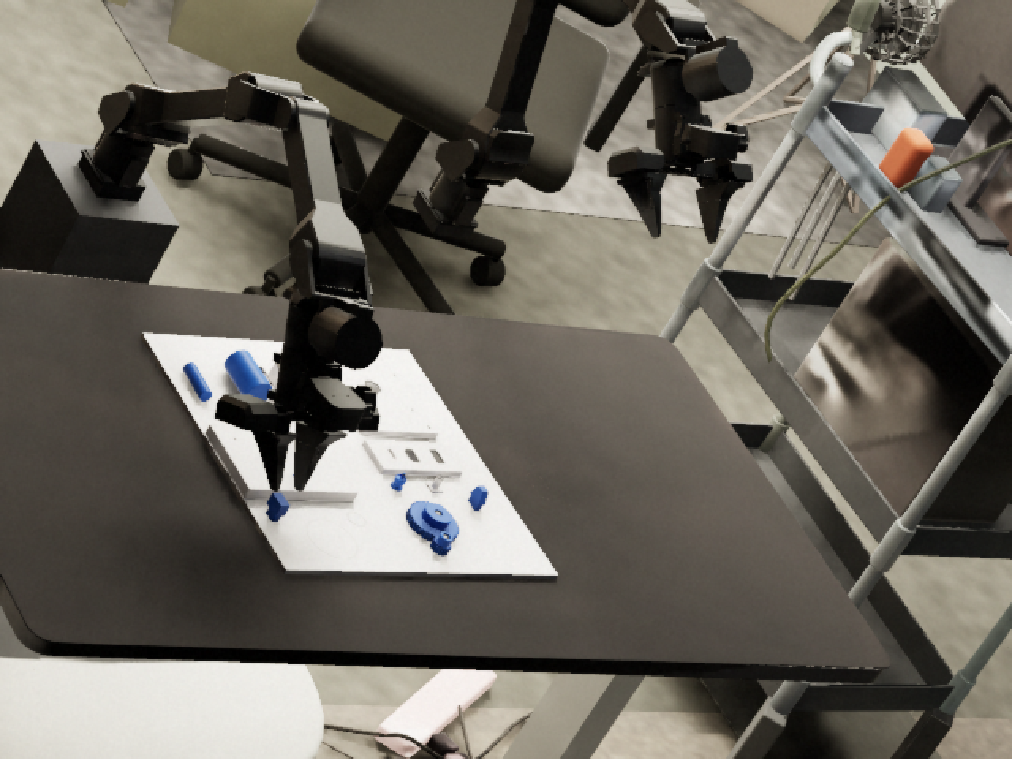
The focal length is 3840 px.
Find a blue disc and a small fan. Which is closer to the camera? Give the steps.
Blue disc: pixel (419, 516), depth ~ 426.2 cm
Small fan: pixel (905, 13), depth ~ 573.4 cm
Depths: 426.2 < 573.4
Closer: blue disc
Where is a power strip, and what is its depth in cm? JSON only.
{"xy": [415, 718], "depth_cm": 547.8}
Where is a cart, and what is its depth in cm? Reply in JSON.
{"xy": [944, 250], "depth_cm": 543.3}
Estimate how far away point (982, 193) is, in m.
5.689
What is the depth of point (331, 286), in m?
4.045
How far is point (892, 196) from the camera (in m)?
5.519
